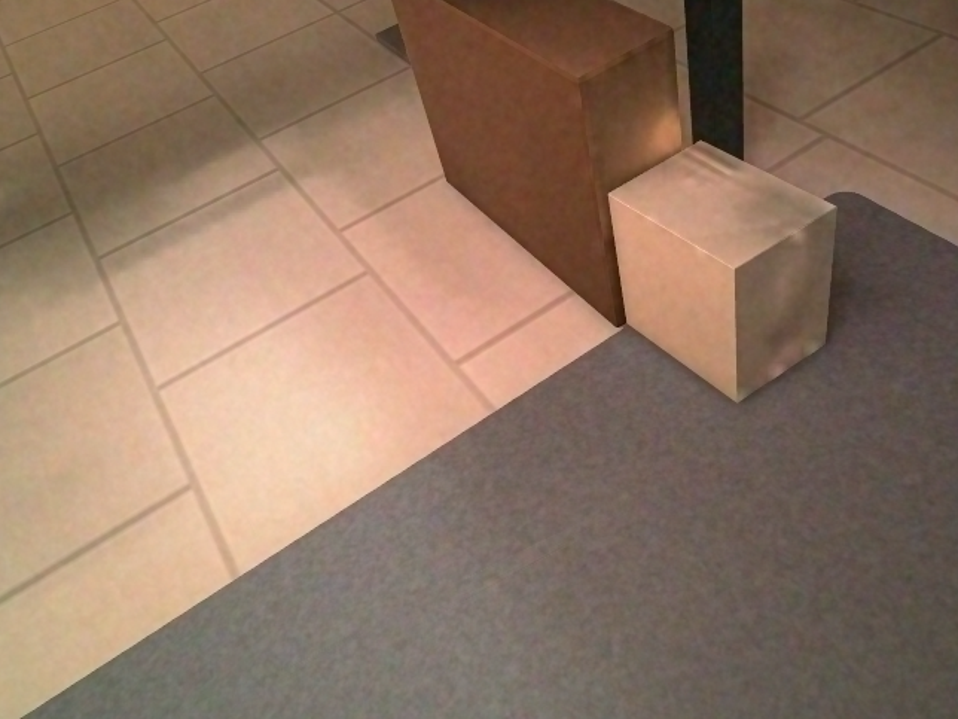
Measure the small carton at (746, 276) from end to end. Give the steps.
Real size ≈ 26.8 cm
Opposite edges: (622, 186), (825, 333)
Size in pixels = √((825 - 622)² + (333 - 186)²) = 251 px
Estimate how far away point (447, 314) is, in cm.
108.2
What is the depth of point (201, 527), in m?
0.91
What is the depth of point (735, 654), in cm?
71.7
